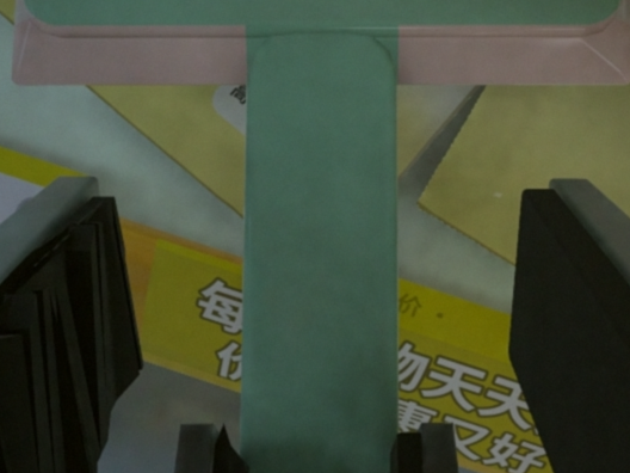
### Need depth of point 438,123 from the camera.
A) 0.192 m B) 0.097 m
A

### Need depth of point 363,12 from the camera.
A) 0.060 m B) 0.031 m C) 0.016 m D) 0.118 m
D

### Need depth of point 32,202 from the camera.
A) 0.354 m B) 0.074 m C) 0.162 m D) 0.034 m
B

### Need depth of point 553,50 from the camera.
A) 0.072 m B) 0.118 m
B

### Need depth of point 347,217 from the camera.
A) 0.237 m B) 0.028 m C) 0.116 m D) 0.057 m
C

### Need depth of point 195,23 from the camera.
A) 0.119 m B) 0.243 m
A

